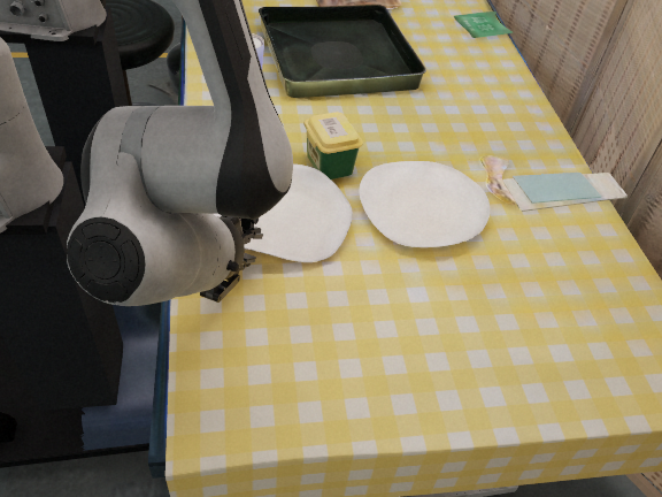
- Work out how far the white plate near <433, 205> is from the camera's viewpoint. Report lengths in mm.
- 991 mm or so.
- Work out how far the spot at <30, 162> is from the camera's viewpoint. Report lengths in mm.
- 873 mm or so.
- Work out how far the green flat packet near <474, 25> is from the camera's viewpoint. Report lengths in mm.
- 1402 mm or so.
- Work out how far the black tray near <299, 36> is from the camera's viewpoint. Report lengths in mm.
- 1309 mm or so.
